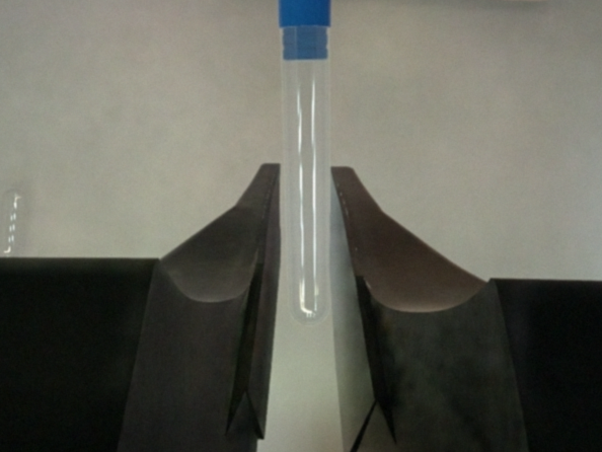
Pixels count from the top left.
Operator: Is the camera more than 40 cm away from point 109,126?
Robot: no
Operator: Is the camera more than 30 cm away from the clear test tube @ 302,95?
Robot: no
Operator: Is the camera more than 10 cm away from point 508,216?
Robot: yes
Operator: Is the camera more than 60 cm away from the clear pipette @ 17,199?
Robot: no
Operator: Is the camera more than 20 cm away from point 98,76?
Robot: yes
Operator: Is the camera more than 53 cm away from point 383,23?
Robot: no
